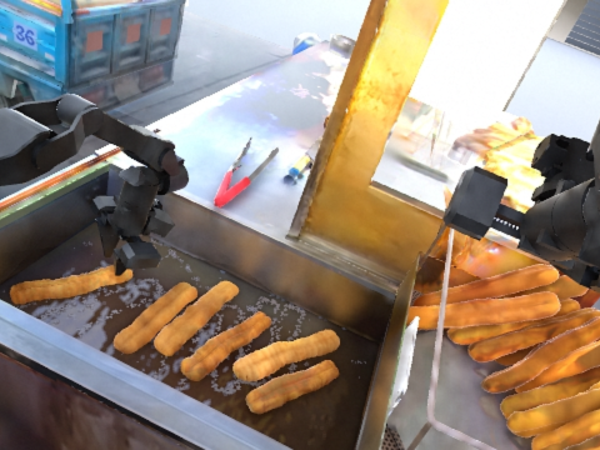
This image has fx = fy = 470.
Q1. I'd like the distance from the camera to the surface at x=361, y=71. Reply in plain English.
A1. It's about 0.775 m away.

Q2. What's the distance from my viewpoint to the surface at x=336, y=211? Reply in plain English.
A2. Depth: 0.916 m.

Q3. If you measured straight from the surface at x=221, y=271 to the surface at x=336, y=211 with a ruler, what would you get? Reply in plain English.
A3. My estimate is 0.291 m.

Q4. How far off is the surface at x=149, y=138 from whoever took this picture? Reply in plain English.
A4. Depth: 0.754 m.

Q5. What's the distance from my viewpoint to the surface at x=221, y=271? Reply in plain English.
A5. It's roughly 1.024 m from the lens.

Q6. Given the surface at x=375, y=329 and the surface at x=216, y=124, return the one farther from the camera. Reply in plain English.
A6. I'd go with the surface at x=216, y=124.

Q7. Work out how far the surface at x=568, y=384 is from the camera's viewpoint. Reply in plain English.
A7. 0.691 m.

